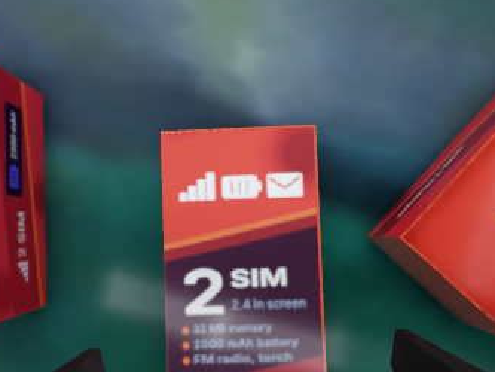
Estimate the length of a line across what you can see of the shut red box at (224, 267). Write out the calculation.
True span ≈ 7.9 cm
Edges: (165, 269), (320, 264)
Span in the image = √((320 - 165)² + (269 - 264)²) = 155 px
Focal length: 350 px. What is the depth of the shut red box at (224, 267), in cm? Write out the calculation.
Distance from the camera = focal length · true span / span in the image = 350 · 7.9 / 155 = 17.8 cm
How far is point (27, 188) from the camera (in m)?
0.220
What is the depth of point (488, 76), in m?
0.233
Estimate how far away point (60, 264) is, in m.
0.237
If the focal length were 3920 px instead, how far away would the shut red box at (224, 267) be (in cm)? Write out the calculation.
Distance from the camera = focal length · true span / span in the image = 3920 · 7.9 / 155 = 199.8 cm
